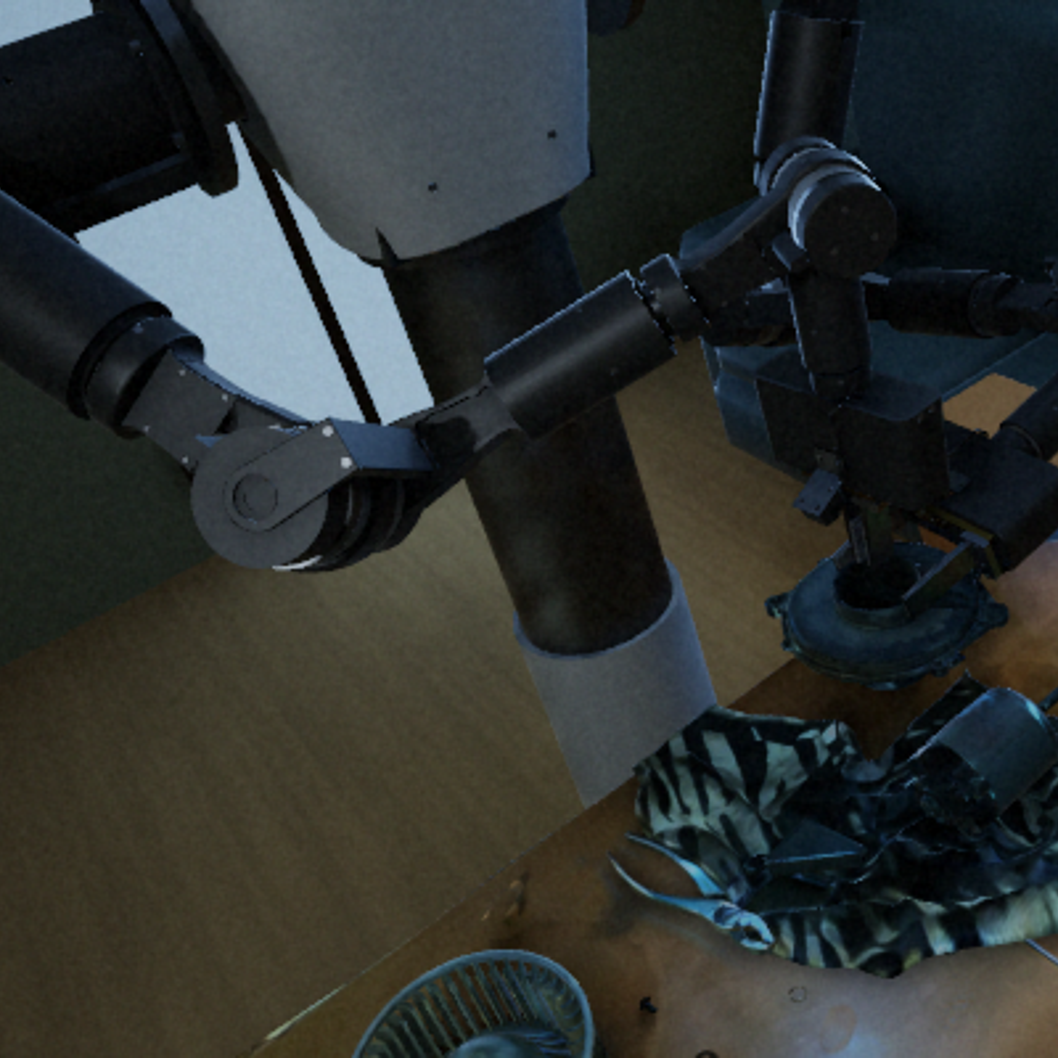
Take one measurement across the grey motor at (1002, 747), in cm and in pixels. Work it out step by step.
Real size ≈ 6.5 cm
Edges: (967, 708), (1034, 782)
Size in pixels = sqrt((1034 - 967)^2 + (782 - 708)^2) = 100 px
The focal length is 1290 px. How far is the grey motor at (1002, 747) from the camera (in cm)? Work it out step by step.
Depth = focal length * real size / size in pixels = 1290 * 6.5 / 100 = 83.8 cm
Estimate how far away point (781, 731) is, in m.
0.996
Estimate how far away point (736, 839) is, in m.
0.920
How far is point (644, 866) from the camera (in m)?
0.932
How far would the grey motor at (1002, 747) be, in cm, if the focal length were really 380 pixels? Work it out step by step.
Depth = focal length * real size / size in pixels = 380 * 6.5 / 100 = 24.7 cm
